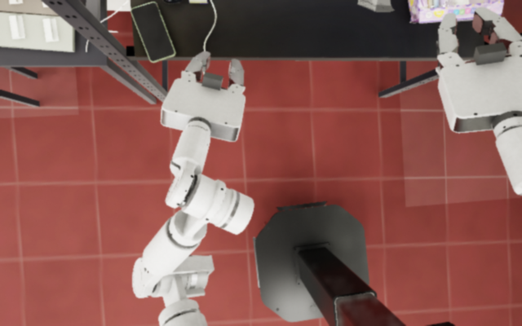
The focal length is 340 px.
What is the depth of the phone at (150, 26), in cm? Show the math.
Real span: about 16.3 cm
Edge pixels: (142, 4), (164, 59)
Span in the image = sqrt((164 - 142)^2 + (59 - 4)^2) = 59 px
Distance from the camera = focal length * real span / span in the image = 340 * 16.3 / 59 = 93.9 cm
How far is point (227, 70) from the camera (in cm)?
176.6
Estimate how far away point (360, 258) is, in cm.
158.6
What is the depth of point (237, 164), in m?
1.779
